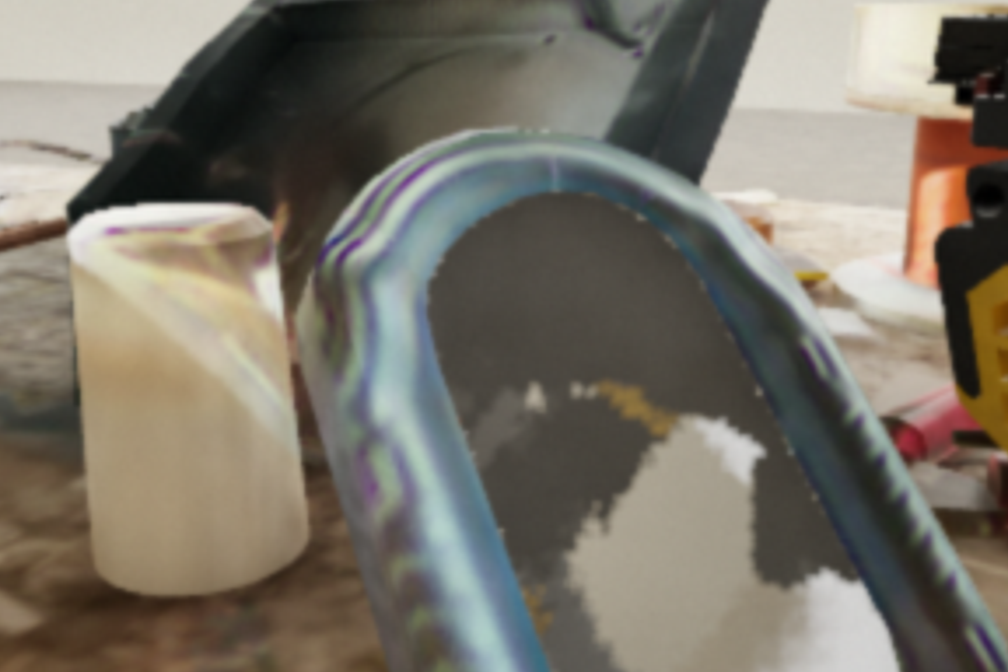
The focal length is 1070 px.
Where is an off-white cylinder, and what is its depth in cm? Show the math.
Location: (180, 400)
Endpoints: (172, 203), (205, 594)
Apparent size = √((205 − 172)² + (594 − 203)²) = 392 px
Actual size ≈ 7.8 cm
Depth = focal length × actual size / apparent size = 1070 × 7.8 / 392 = 21.3 cm
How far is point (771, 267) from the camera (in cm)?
18.3
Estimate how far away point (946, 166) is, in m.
0.402
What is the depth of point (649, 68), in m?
0.270
